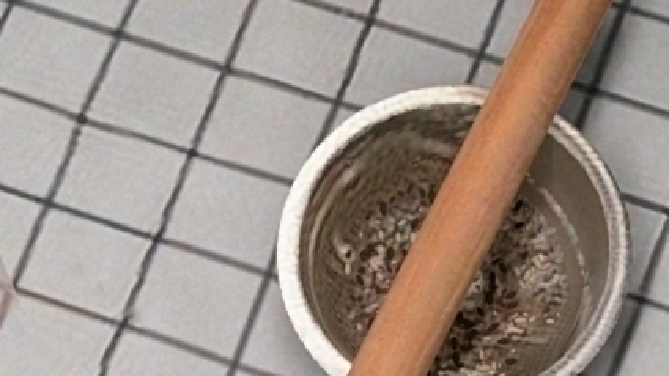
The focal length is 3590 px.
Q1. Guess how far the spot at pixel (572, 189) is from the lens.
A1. It's 1.43 m away.

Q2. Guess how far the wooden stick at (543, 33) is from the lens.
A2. It's 1.40 m away.

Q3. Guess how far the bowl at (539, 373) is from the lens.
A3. It's 1.42 m away.

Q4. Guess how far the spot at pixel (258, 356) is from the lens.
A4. It's 1.45 m away.

